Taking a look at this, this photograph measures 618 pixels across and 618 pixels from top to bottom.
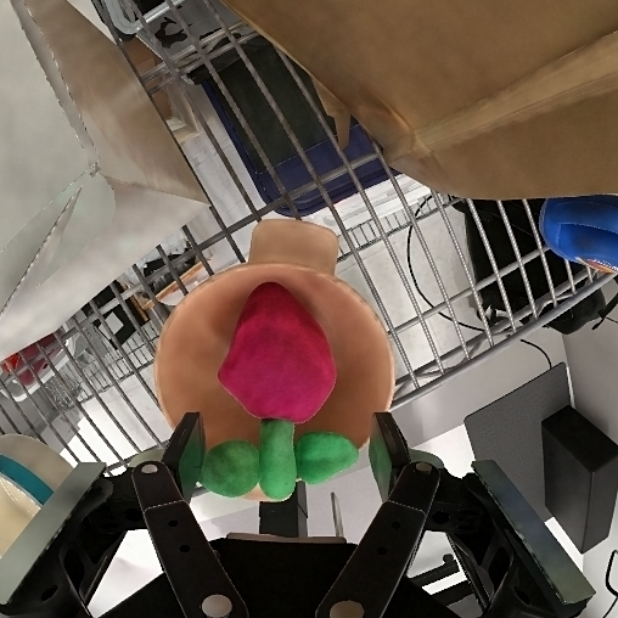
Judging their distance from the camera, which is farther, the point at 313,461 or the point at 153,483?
the point at 313,461

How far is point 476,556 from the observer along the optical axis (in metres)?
0.091

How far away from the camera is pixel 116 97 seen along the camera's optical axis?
0.121 meters

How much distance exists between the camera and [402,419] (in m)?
1.087

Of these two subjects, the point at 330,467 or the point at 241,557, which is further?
the point at 330,467

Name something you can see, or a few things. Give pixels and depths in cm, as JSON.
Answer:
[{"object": "magenta plush vegetable", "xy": [282, 347], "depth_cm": 18.1}]

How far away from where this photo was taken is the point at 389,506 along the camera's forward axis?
0.278ft

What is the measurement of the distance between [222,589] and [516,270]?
896mm

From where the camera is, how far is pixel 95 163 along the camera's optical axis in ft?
0.235

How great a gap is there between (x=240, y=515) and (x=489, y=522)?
1274mm

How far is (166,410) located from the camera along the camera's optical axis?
6.98 inches

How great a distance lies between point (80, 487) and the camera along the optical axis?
0.087 metres

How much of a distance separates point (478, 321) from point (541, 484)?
827 millimetres

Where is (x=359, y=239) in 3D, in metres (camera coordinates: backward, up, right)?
(-0.946, 0.178, 0.128)

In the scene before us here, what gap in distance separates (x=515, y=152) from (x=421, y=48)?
0.049 metres

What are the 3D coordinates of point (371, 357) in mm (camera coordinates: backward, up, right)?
(-207, -26, 35)

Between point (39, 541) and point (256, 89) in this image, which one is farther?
point (256, 89)

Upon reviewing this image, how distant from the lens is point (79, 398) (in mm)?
1014
